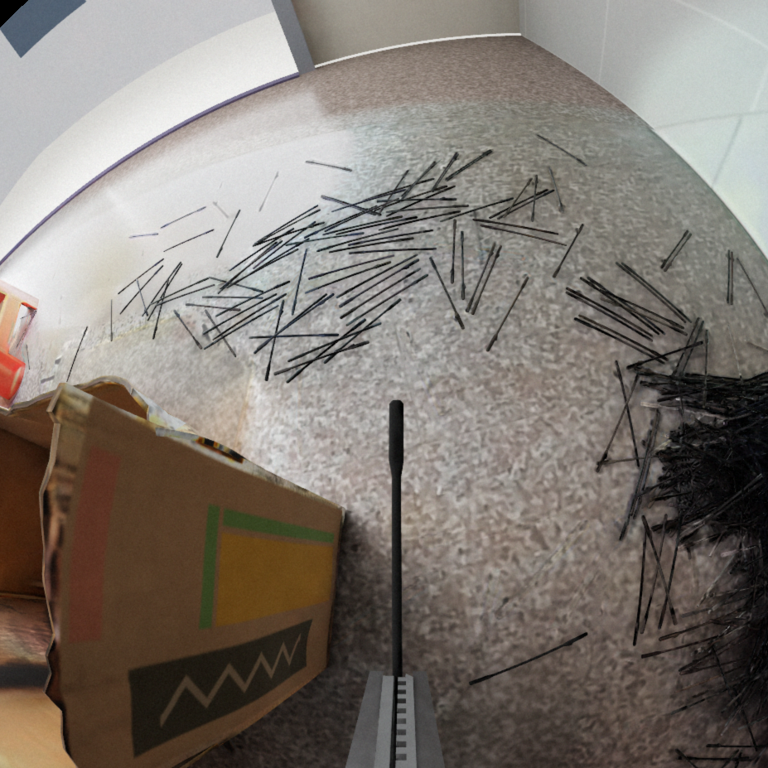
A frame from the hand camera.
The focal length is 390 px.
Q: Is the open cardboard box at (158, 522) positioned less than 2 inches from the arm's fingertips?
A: No.
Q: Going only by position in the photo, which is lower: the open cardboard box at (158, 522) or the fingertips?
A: The fingertips.
